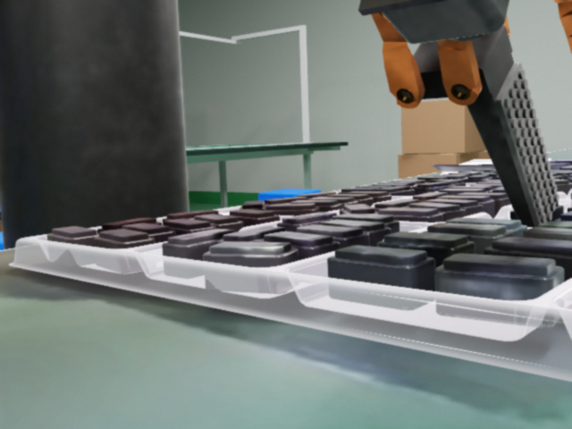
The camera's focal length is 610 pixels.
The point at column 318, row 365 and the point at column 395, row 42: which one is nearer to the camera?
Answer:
point at column 318, row 365
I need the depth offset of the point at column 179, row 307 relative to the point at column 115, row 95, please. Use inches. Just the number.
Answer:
-10.6
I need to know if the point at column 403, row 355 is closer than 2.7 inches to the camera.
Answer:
Nope.
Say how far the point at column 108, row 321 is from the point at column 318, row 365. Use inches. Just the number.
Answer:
2.8
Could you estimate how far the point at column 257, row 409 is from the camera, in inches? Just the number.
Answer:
4.6
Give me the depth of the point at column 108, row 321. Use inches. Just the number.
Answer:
7.0
